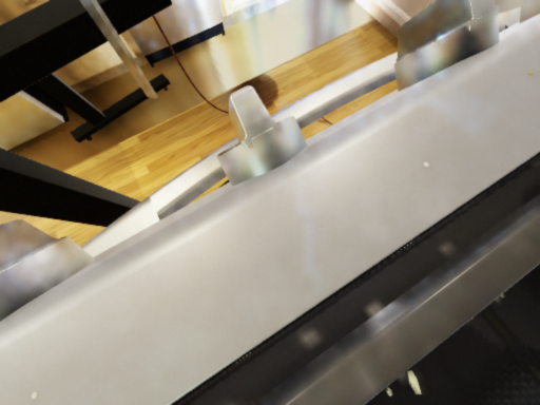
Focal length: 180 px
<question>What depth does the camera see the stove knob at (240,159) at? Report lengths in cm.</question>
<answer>~7.7cm</answer>
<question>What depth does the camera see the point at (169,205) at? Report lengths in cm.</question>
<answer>~16.6cm</answer>
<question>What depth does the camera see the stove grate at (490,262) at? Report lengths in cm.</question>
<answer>~5.6cm</answer>
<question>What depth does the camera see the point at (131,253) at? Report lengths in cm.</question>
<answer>~6.8cm</answer>
